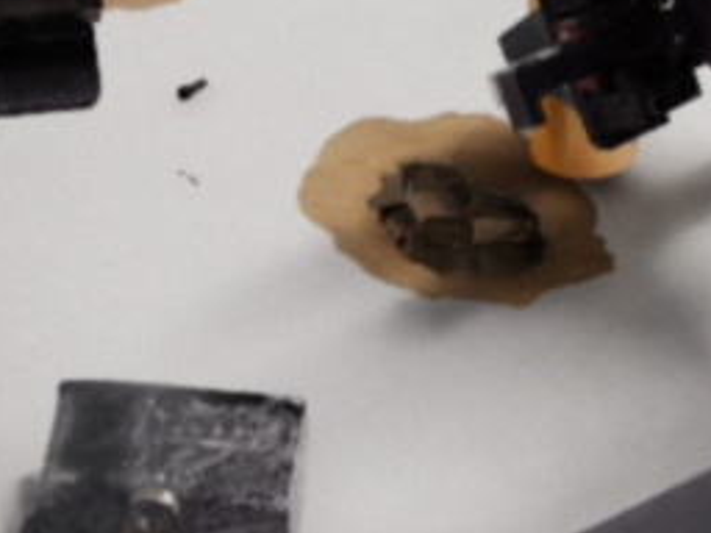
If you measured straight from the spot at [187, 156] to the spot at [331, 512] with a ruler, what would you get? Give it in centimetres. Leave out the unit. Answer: 18.9
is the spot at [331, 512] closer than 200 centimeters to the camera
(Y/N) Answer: Y.
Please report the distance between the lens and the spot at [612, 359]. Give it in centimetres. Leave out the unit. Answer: 90.9
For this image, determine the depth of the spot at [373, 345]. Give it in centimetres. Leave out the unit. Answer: 91.5
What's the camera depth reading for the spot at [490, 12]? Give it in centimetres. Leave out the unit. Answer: 108.5
